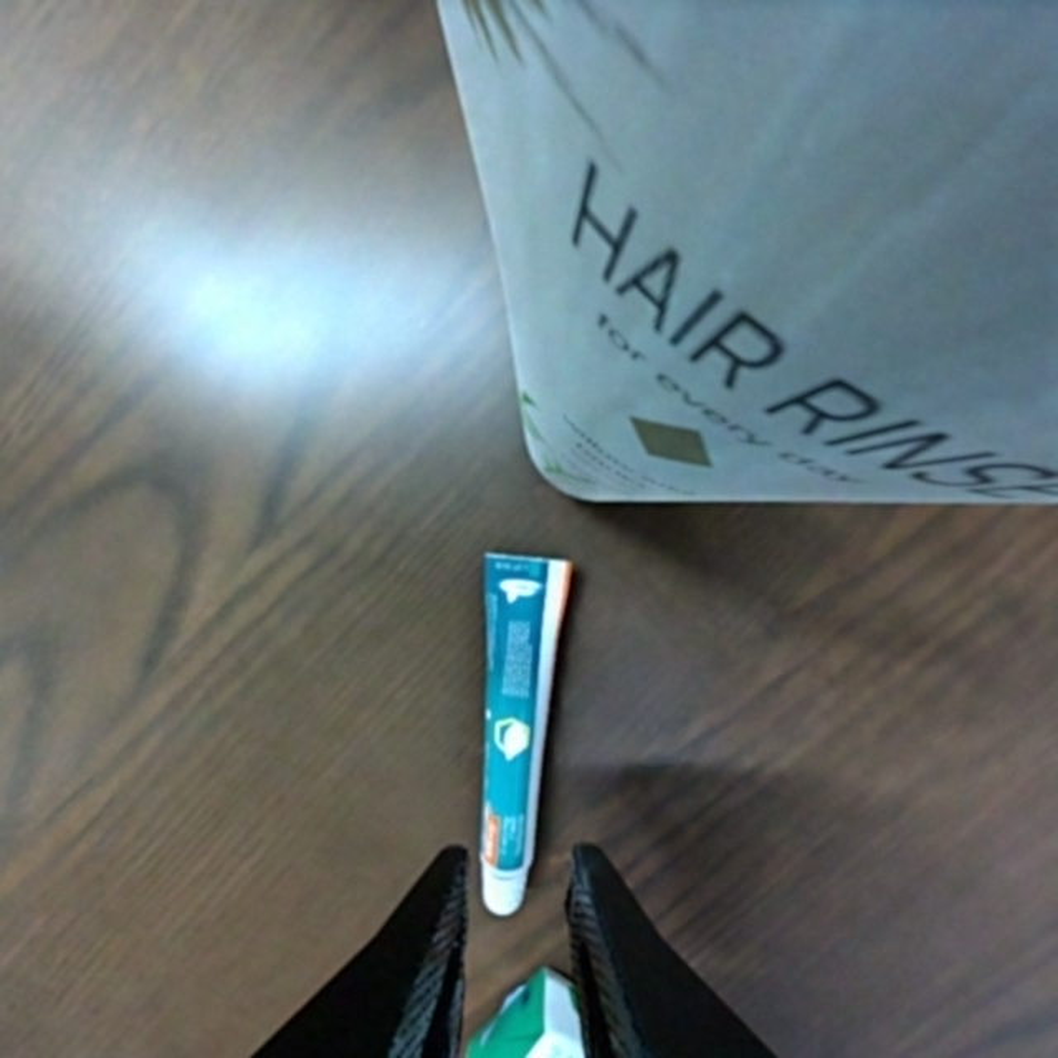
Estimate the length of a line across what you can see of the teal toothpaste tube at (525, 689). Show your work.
Actual size ≈ 12.4 cm
Opposite edges: (522, 872), (528, 558)
Apparent size = √((528 − 522)² + (872 − 558)²) = 314 px
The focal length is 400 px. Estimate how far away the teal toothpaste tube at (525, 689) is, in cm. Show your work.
Distance = focal length × actual size ÷ apparent size = 400 × 12.4 ÷ 314 = 15.8 cm
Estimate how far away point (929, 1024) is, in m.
0.187
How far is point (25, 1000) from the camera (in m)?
0.185
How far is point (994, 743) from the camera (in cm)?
17.2
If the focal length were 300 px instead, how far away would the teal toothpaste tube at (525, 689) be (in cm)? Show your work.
Distance = focal length × actual size ÷ apparent size = 300 × 12.4 ÷ 314 = 11.8 cm
